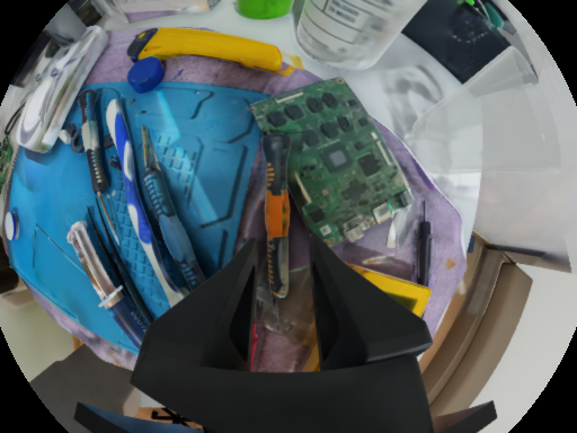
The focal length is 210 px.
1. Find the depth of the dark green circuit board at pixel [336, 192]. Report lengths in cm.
It's about 13.8 cm away.
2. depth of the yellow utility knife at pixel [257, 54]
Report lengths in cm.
I'd say 12.2 cm.
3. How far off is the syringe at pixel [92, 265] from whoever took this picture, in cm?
10.6 cm from the camera.
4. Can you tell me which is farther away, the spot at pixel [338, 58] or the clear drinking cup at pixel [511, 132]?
The spot at pixel [338, 58] is further.
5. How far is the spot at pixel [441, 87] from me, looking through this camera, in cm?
About 16.6 cm from the camera.
